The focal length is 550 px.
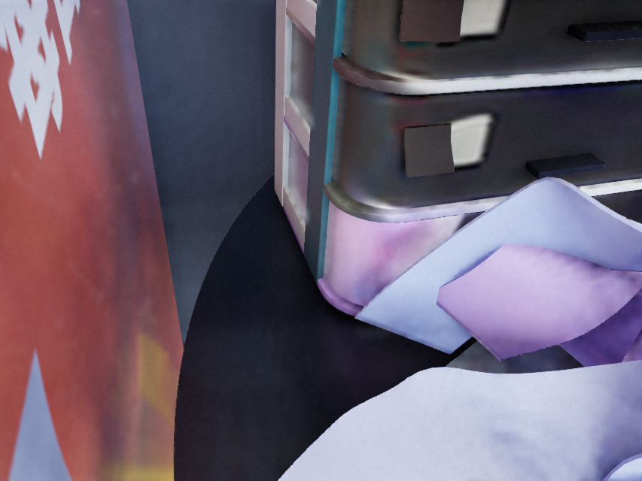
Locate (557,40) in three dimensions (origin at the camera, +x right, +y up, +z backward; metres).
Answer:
(0.102, 0.087, -0.236)

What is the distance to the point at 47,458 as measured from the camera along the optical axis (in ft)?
0.454

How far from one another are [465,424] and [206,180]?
48.3cm

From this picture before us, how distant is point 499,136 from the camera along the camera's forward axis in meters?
0.260

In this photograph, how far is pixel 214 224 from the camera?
2.125 ft

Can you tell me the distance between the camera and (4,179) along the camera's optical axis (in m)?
0.127

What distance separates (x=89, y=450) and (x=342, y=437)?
3.26 inches

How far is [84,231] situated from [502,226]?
153 millimetres

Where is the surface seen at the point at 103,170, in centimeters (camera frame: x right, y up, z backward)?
(-9.6, 3.1, -24.3)

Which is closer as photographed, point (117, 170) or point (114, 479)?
point (114, 479)

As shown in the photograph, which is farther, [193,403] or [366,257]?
[366,257]

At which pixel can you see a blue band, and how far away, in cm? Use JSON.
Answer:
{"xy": [608, 243], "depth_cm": 19.3}

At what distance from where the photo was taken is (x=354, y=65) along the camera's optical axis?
0.241 meters

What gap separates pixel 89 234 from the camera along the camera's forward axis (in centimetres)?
20.5

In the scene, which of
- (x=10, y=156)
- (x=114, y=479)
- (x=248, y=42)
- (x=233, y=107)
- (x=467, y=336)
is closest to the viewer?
(x=10, y=156)

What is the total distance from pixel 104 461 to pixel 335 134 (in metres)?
0.176

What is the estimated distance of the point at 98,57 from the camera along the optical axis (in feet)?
0.837

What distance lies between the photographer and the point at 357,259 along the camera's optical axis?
11.50 inches
